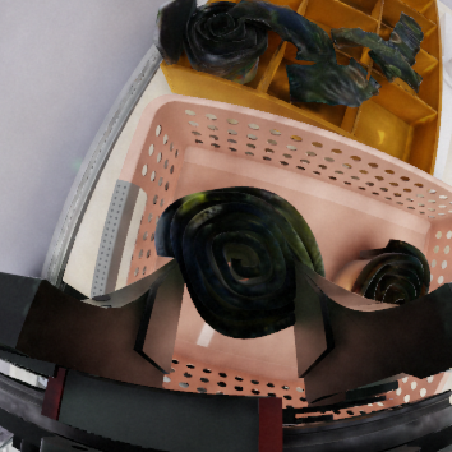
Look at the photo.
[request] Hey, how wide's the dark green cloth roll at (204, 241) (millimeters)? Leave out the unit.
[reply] 71
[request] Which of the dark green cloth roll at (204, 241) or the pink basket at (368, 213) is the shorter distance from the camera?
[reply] dark green cloth roll
